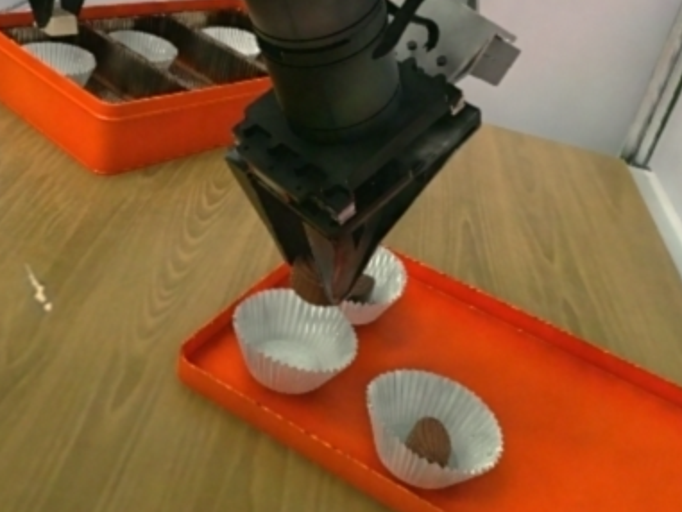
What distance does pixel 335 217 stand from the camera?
34.0cm

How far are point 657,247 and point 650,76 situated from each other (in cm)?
26.3

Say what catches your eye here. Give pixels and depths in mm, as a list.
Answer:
- white pleated paper baking cup [276, 326]: 483 mm
- orange box [25, 93]: 634 mm

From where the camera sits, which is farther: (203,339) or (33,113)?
(33,113)

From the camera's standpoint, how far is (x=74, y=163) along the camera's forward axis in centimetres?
60.9

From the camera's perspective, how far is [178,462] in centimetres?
39.5

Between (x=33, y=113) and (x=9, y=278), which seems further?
(x=33, y=113)

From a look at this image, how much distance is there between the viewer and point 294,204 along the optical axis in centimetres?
35.2

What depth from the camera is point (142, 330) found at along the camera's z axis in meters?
0.468

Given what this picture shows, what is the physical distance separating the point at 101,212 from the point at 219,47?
279 mm

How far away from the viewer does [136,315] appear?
0.478m

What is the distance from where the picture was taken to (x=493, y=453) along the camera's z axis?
0.416 meters

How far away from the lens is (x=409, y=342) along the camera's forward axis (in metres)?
0.517

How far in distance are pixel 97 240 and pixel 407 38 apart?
0.891 ft

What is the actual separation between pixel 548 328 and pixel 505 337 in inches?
1.21

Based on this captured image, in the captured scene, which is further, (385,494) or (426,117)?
(385,494)

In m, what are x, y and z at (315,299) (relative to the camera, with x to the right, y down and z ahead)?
(-0.014, 0.023, 0.416)

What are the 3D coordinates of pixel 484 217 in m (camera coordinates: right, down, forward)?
(0.128, -0.035, 0.692)
